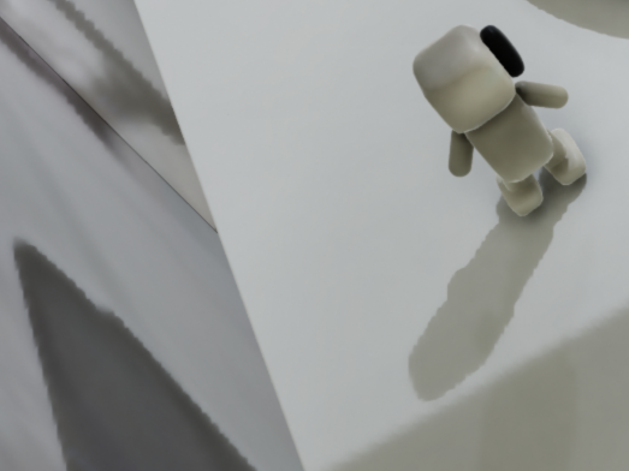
Along the camera's viewing axis, the desk toy located at [466, 83] is 79.7cm out.
Along the camera's viewing axis, the surface at [587, 106] is 85.8cm out.
Along the camera's viewing axis, the surface at [58, 227] is 150.4cm out.
Along the camera's viewing axis, the surface at [302, 206] is 91.8cm out.
Along the camera's viewing axis, the surface at [232, 79] is 99.3cm out.
Along the camera's viewing axis, the surface at [201, 266] is 174.6cm out.
From the lens, the surface at [11, 441] is about 121.1cm away.
